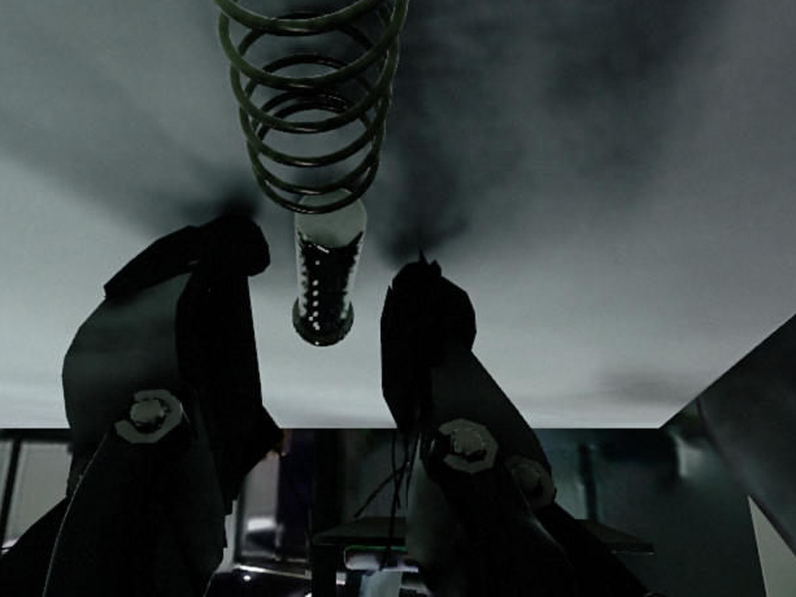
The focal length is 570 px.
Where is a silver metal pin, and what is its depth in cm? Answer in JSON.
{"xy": [320, 251], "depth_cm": 9.1}
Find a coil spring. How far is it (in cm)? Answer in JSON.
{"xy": [357, 11], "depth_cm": 3.9}
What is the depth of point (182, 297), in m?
0.09
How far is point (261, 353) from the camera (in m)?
0.25
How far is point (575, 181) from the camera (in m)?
0.09
